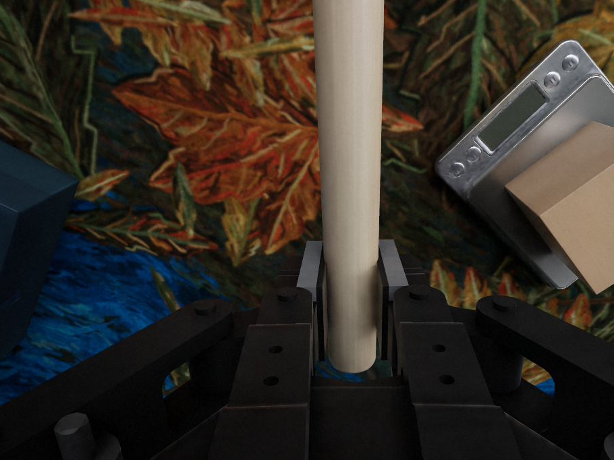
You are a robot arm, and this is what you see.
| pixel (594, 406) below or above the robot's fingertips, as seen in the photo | below |
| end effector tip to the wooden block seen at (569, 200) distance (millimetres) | 150 |
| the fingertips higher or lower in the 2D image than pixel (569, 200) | lower |
